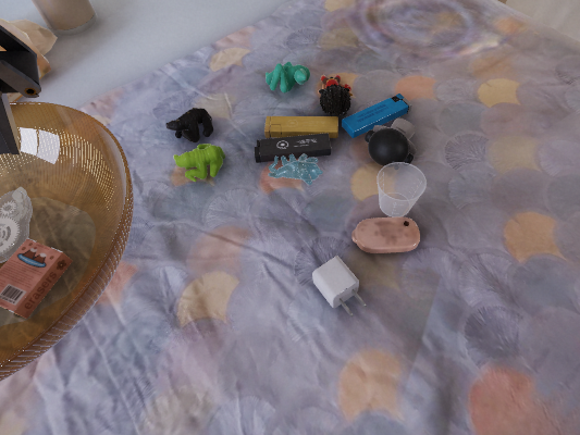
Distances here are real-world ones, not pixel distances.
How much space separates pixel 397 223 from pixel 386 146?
76 mm

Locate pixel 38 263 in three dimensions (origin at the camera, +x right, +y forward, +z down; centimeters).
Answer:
(-21.5, 33.3, 4.0)

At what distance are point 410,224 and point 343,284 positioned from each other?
0.09 metres

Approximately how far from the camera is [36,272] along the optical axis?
0.33 meters

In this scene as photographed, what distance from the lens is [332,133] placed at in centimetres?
40.8

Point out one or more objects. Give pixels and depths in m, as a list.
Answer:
- gold lighter (296, 127): 0.413 m
- white plug charger (333, 276): 0.301 m
- small pink box (48, 263): 0.332 m
- blue lighter (375, 111): 0.417 m
- pink rounded oblong block (390, 240): 0.332 m
- black rectangular box (312, 148): 0.395 m

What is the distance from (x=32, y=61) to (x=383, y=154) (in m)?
0.28

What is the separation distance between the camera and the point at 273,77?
1.438 ft

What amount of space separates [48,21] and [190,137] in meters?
0.33

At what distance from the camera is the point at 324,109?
417mm

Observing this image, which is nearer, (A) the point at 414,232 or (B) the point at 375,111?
(A) the point at 414,232

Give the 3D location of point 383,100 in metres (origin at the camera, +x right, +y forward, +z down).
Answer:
(0.106, 0.425, -0.132)

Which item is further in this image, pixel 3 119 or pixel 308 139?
pixel 308 139

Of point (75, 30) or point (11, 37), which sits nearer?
point (11, 37)

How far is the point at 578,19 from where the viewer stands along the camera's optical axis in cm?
70.0

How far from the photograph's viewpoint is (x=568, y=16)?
2.332 ft

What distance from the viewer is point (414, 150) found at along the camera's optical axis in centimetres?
38.4

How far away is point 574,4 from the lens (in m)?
0.70
